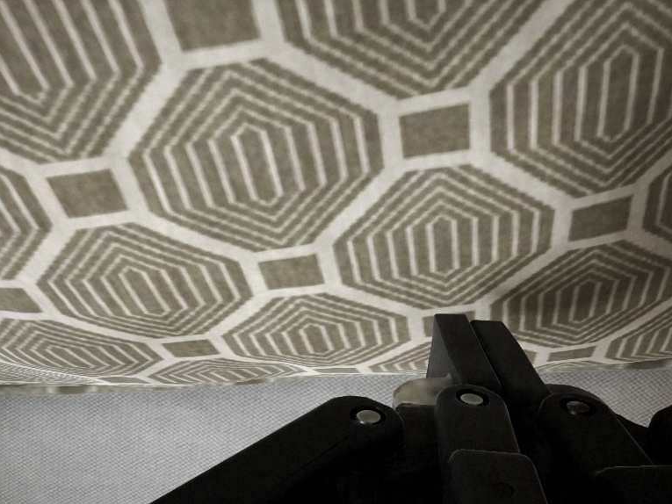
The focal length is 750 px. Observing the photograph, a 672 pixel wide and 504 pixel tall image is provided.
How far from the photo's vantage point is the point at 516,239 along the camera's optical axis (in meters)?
0.16

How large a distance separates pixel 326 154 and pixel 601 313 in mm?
93

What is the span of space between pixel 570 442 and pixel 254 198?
7.2 centimetres

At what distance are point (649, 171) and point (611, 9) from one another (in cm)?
4.0

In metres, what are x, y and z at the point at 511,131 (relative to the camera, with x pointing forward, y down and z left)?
(0.139, -0.022, -0.033)

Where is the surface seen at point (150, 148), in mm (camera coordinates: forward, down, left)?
(134, -19, 33)

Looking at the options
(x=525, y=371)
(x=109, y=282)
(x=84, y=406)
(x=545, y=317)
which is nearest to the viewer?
(x=525, y=371)

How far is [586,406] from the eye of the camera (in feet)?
0.40

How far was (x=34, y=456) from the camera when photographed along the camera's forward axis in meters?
0.31

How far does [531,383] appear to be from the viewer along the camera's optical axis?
13.5 cm

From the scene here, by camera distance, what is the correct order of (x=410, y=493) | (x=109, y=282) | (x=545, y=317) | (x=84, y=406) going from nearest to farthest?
(x=410, y=493), (x=109, y=282), (x=545, y=317), (x=84, y=406)

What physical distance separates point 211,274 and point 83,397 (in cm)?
16.3

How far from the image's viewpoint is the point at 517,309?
0.598 feet

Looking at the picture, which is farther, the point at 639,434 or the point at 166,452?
the point at 166,452

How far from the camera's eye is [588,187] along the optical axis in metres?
0.15

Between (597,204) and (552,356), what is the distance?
68 mm

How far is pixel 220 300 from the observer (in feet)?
0.56

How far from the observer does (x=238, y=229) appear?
0.495 ft

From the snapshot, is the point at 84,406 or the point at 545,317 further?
the point at 84,406

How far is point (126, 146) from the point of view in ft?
0.44

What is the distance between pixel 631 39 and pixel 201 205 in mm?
83

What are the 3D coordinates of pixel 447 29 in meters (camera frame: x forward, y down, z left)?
(0.123, -0.037, -0.018)

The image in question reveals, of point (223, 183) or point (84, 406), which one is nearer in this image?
point (223, 183)
